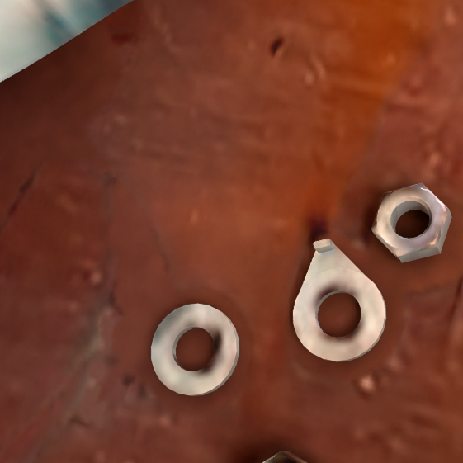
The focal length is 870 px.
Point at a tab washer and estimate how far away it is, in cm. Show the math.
Location: (318, 277)
Edges: (304, 280), (372, 347)
Span in pixels = √((372 - 304)² + (347 - 280)²) = 95 px
True span ≈ 1.8 cm
Depth = focal length · true span / span in pixels = 870 · 1.8 / 95 = 16.5 cm
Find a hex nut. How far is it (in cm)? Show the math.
Location: (387, 208)
Edges: (383, 193), (440, 251)
Span in pixels = √((440 - 383)² + (251 - 193)²) = 81 px
True span ≈ 1.4 cm
Depth = focal length · true span / span in pixels = 870 · 1.4 / 81 = 15.0 cm
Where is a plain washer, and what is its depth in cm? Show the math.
Location: (188, 382)
Edges: (174, 391), (215, 308)
Span in pixels = √((215 - 174)² + (391 - 308)²) = 93 px
True span ≈ 1.7 cm
Depth = focal length · true span / span in pixels = 870 · 1.7 / 93 = 15.9 cm
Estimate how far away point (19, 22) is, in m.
0.12
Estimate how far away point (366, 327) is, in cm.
15.3
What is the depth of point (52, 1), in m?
0.12
